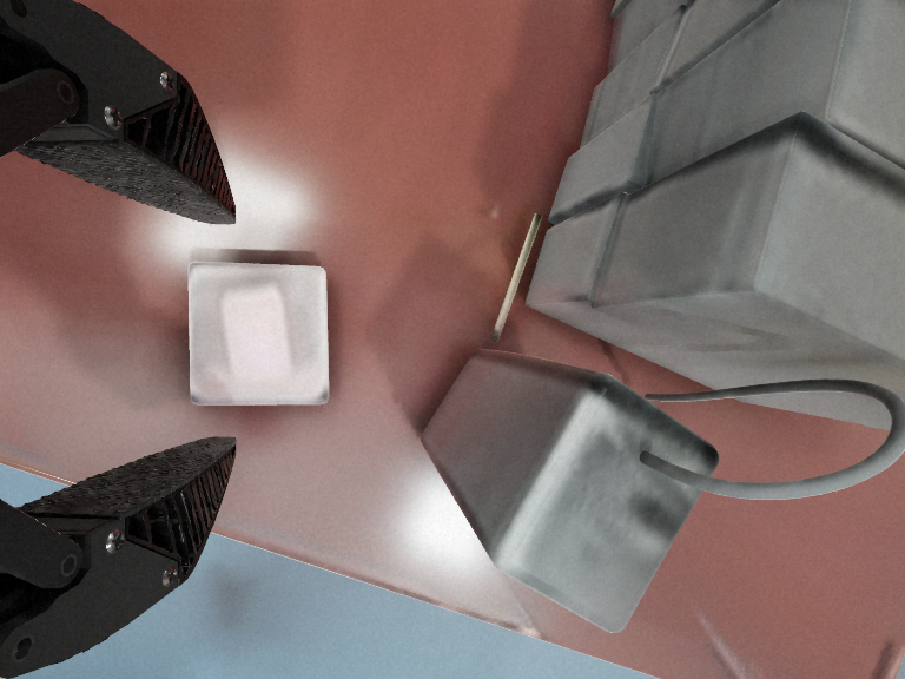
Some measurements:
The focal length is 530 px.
Prompt: Which is closest to the gripper fingers — the surface at 114,279 or the wooden stick? Answer in JSON.
Response: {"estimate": "surface at 114,279"}

Prompt: vertical distance from gripper axis to the surface at 866,600 (end-effector frame), in meters? No need to be exact. Answer in JSON. Count down as positive.
Response: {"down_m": 0.15}

Prompt: distance left right from fingers to the surface at 347,185, in meters? No need to be exact. Answer in JSON. Positive means right.
Response: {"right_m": 0.03}

Prompt: Project the fingertip-to-surface at 866,600 vector onto the approach axis: how long is it, in meters? No need to be exact. Answer in JSON.
Response: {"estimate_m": 0.12}

